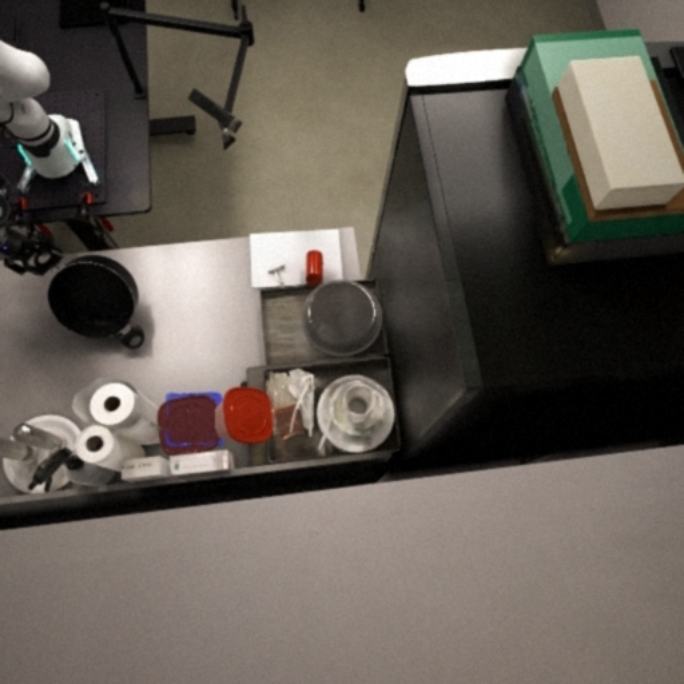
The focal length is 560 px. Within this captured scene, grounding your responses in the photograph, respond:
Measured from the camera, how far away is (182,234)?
9.576 feet

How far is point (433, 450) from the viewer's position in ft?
5.612

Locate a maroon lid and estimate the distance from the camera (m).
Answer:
[182,428], 1.606 m

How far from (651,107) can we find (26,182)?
5.775ft

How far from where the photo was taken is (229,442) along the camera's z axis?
168.4 cm

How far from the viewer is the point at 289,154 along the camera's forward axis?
10.179 ft

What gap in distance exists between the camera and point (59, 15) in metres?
2.038

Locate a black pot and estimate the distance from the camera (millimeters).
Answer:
(111, 299), 1767 millimeters

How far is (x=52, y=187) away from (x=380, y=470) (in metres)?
1.601

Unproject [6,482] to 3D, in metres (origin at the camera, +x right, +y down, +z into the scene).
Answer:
(-0.973, 0.408, 1.622)

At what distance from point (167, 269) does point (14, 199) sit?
1.726ft

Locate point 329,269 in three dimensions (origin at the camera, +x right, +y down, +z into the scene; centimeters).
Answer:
(-4.2, -24.3, 187.2)

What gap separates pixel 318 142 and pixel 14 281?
185.8cm

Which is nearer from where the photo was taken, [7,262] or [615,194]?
[615,194]

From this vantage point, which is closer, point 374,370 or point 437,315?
point 437,315

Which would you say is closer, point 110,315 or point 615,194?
point 615,194

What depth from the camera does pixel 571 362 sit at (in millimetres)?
999

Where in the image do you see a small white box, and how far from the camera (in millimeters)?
(144, 469), 1485 millimeters

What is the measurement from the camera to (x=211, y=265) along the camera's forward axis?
1868mm

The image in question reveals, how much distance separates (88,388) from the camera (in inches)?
57.40
